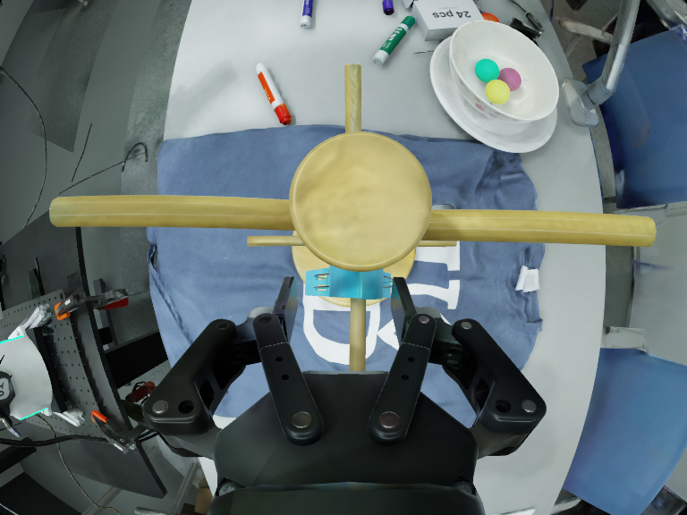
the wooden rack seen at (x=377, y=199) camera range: 45 mm
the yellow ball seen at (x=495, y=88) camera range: 335 mm
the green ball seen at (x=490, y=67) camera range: 330 mm
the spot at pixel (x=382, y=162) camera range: 44 mm
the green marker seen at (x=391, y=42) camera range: 367 mm
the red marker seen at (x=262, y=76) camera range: 375 mm
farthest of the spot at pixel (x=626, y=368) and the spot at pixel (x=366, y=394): The spot at pixel (x=626, y=368)
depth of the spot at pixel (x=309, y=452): 71 mm
